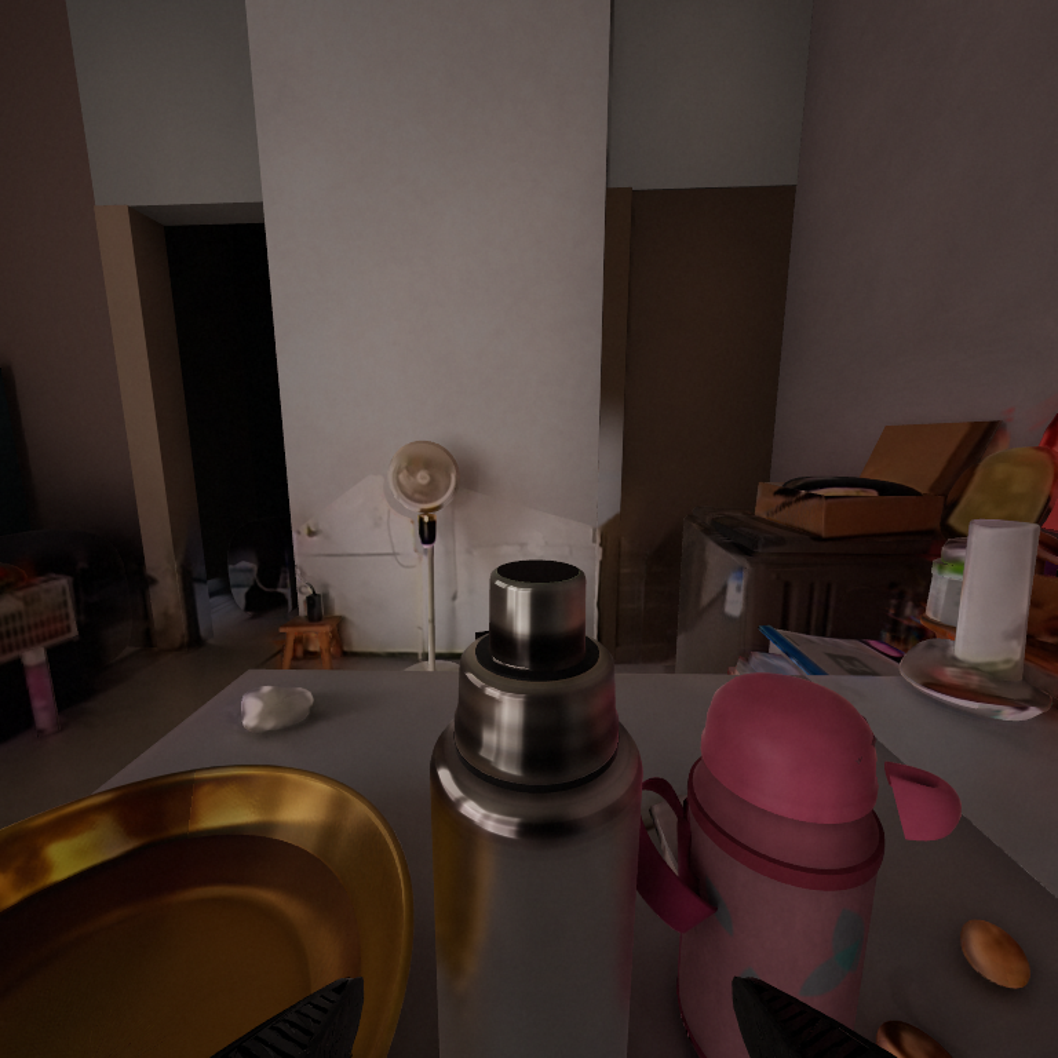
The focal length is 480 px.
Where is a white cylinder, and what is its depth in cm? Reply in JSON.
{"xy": [1007, 583], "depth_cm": 58.8}
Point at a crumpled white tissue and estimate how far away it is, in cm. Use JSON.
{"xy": [255, 717], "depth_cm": 54.2}
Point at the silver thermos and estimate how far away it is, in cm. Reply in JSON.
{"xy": [533, 904], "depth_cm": 16.6}
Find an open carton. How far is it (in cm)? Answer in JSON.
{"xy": [919, 484], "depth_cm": 117.6}
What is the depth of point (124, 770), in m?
0.490
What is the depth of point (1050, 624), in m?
0.681
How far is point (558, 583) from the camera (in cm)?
17.4
